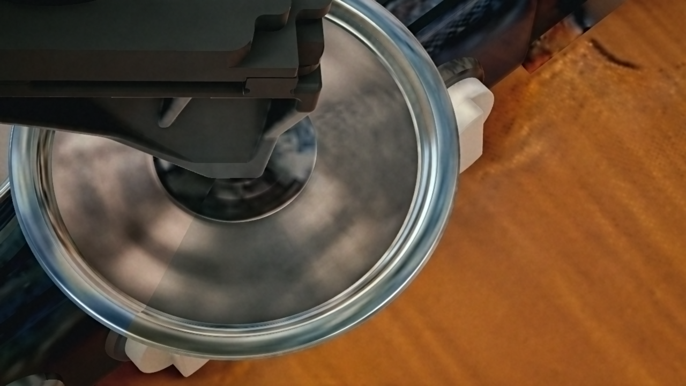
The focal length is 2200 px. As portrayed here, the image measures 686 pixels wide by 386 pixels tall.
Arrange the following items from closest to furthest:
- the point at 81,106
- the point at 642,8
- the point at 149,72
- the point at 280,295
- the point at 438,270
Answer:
the point at 149,72 < the point at 81,106 < the point at 280,295 < the point at 438,270 < the point at 642,8

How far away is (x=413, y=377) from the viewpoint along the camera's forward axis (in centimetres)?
57.3

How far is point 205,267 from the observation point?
0.472m

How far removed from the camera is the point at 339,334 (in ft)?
1.521

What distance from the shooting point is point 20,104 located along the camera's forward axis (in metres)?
0.418

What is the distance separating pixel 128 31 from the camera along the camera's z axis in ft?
1.215

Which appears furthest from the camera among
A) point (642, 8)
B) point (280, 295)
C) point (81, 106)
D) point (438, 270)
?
point (642, 8)

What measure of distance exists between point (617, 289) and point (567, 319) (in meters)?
0.017

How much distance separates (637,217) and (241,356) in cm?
17.2

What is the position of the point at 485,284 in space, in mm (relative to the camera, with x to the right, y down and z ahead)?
(38, 24, 586)

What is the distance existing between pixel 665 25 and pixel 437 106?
15.7 centimetres

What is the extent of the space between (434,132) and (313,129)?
2.7cm

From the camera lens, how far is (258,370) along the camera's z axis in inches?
22.55

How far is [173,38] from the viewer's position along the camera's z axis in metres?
0.371

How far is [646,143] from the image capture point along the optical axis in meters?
0.607

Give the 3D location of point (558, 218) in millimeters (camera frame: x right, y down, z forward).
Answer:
(59, 7, 596)

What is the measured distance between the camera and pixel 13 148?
0.481m

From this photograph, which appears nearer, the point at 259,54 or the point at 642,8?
the point at 259,54

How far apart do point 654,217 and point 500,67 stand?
0.059m

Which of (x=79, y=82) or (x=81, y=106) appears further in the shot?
(x=81, y=106)

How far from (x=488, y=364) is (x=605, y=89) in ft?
0.298

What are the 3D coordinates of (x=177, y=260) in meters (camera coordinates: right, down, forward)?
(-0.036, 0.015, 0.472)

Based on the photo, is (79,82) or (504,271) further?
(504,271)
